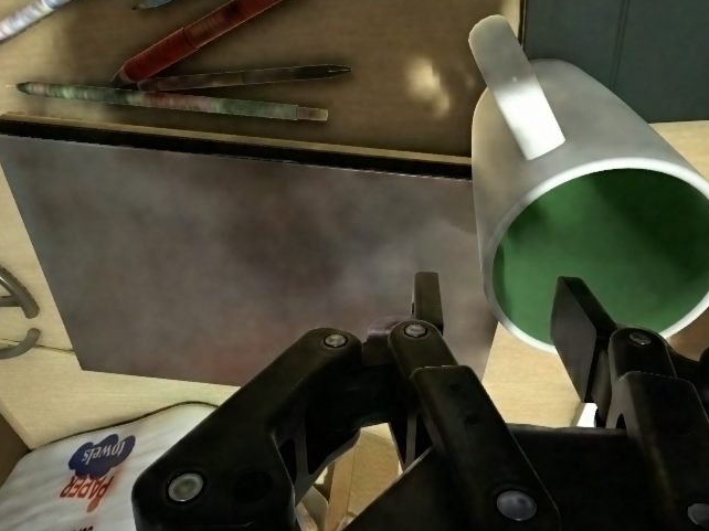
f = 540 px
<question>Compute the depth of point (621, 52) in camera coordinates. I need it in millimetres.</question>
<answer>The depth is 282 millimetres.</answer>
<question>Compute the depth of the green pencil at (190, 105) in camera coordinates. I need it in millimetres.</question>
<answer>The depth is 335 millimetres.</answer>
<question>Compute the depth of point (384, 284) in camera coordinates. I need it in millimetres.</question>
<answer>The depth is 388 millimetres.</answer>
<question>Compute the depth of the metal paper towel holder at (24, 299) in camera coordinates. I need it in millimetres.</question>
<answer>The depth is 461 millimetres.</answer>
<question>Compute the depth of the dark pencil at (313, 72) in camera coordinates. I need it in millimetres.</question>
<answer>The depth is 314 millimetres.</answer>
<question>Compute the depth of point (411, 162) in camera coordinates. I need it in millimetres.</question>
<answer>The depth is 333 millimetres.</answer>
